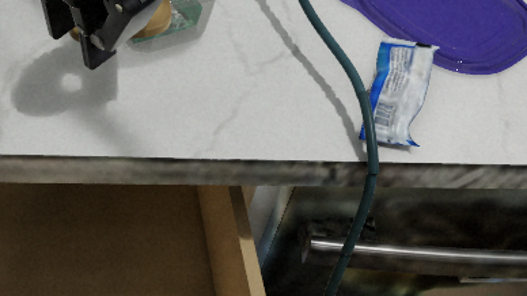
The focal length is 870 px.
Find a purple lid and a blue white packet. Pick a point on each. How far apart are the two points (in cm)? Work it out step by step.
Purple lid: pixel (486, 42), depth ~ 81.5 cm
Blue white packet: pixel (395, 56), depth ~ 76.0 cm
Difference across the image ~ 9.9 cm
Depth difference = 81.5 - 76.0 = 5.5 cm
Distance = sqrt(difference across the image**2 + depth difference**2) = sqrt(9.9**2 + 5.5**2) = 11.3 cm
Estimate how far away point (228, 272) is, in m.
0.75
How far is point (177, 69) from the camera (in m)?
0.71
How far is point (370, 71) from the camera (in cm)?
75.6
